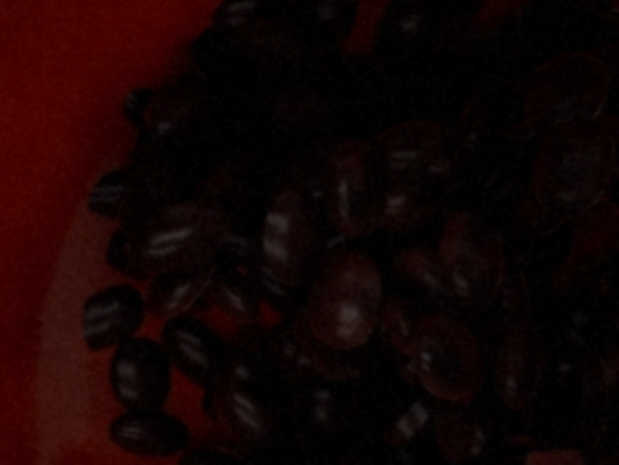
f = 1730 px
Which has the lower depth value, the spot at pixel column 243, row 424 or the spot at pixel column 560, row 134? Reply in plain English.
The nearer to the camera, of the spot at pixel column 243, row 424 and the spot at pixel column 560, row 134, is the spot at pixel column 560, row 134.
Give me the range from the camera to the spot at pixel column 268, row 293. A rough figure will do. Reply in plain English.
The camera's distance to the spot at pixel column 268, row 293 comes out to 20 cm.
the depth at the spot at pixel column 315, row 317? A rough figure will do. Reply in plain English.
Along the camera's viewing axis, the spot at pixel column 315, row 317 is 18 cm out.
